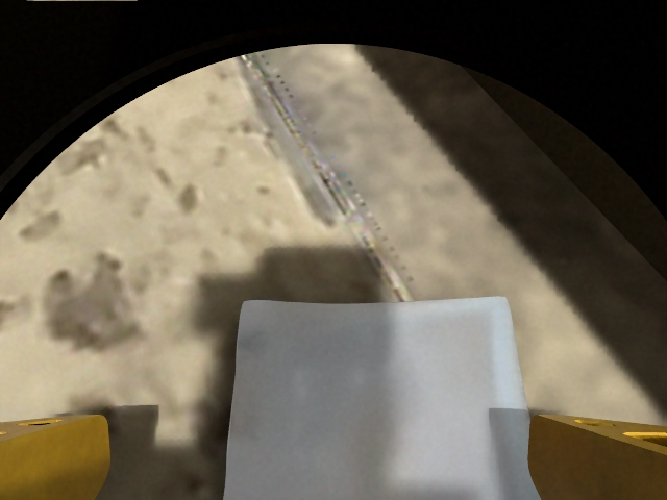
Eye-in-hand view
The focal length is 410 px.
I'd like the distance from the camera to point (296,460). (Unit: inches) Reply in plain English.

The camera sees point (296,460) at a depth of 4.4 inches.

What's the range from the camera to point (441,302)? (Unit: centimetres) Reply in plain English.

The estimated depth of point (441,302) from the camera is 12.7 centimetres.

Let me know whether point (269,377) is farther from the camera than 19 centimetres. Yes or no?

no

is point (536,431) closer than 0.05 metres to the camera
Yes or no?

no

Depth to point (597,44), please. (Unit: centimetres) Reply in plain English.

Point (597,44) lies at roughly 1.5 centimetres from the camera.

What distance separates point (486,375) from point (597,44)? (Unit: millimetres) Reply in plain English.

The real-world distance between point (486,375) and point (597,44) is approximately 115 millimetres.

